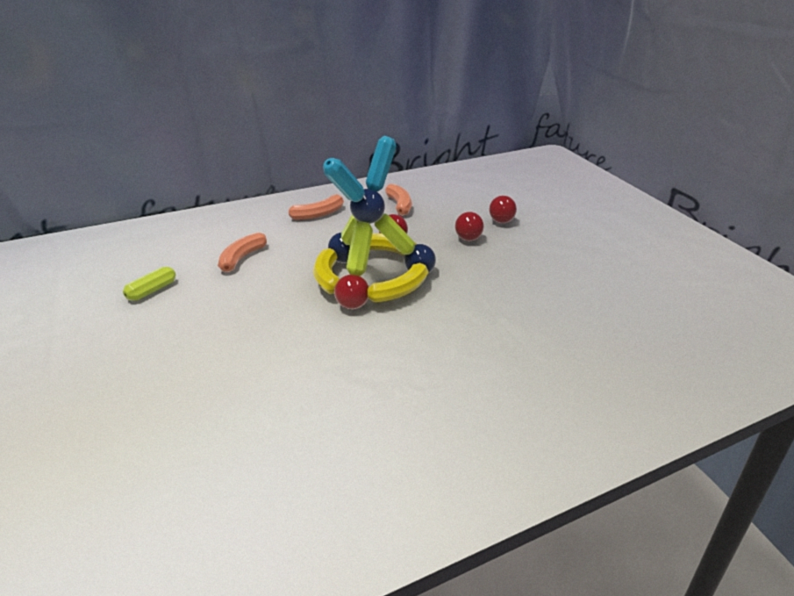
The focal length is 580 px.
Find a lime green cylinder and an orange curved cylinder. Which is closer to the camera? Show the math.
Lime green cylinder: pixel (146, 288), depth ≈ 59.7 cm
Orange curved cylinder: pixel (304, 213), depth ≈ 74.0 cm
Compare the depths: 59.7 < 74.0
Closer to the camera: lime green cylinder
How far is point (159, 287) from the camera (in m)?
0.61
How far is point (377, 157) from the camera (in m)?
0.57
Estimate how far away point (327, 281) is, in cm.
58.8
